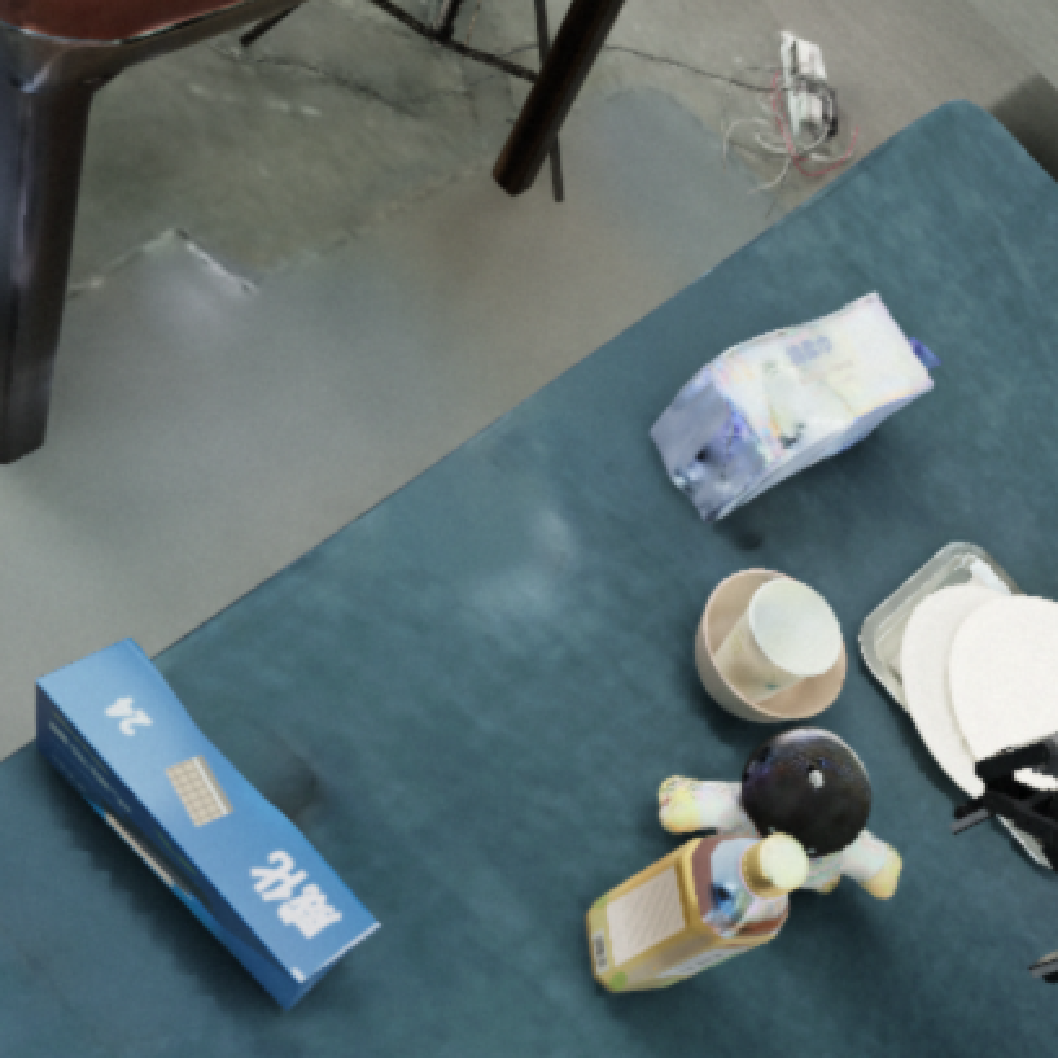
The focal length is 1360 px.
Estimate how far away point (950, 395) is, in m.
1.296
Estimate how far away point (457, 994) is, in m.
0.844
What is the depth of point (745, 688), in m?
1.004
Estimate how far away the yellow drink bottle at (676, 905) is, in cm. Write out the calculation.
True size ≈ 7.3 cm
Endpoints: (656, 861), (705, 969)
Apparent size = sqrt((705 - 656)^2 + (969 - 861)^2) = 119 px
Depth = focal length * true size / apparent size = 1360 * 7.3 / 119 = 83.4 cm
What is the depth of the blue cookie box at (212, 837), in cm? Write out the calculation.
True size ≈ 21.8 cm
Endpoints: (62, 668), (329, 968)
Apparent size = sqrt((329 - 62)^2 + (968 - 668)^2) = 402 px
Depth = focal length * true size / apparent size = 1360 * 21.8 / 402 = 73.8 cm
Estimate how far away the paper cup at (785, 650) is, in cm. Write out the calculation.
True size ≈ 6.4 cm
Endpoints: (747, 612), (811, 676)
Apparent size = sqrt((811 - 747)^2 + (676 - 612)^2) = 91 px
Depth = focal length * true size / apparent size = 1360 * 6.4 / 91 = 95.6 cm
